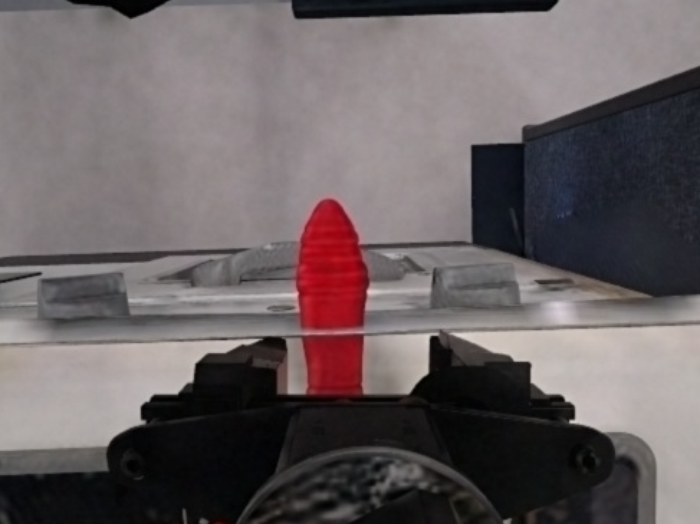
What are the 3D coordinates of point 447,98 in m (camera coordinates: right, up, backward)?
(0.139, 0.233, -0.890)

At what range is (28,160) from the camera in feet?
2.927

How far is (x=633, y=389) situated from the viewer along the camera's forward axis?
9.08 inches

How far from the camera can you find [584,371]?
0.230m

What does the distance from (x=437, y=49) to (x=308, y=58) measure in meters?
0.183

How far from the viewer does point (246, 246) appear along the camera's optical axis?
905 millimetres

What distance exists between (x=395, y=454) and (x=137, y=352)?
0.173 metres

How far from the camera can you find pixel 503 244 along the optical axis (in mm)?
905

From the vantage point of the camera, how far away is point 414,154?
35.28 inches

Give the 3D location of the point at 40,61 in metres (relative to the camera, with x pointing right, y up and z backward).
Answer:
(-0.436, 0.284, -0.881)

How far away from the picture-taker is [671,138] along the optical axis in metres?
0.541

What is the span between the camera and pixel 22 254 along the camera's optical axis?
903 mm

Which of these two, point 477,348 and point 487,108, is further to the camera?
point 487,108

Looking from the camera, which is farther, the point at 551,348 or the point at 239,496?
the point at 551,348

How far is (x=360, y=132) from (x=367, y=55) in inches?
4.25

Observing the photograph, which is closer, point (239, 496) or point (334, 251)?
point (239, 496)

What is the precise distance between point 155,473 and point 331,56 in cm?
83.0

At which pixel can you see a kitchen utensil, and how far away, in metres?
[339,287], 0.201 metres
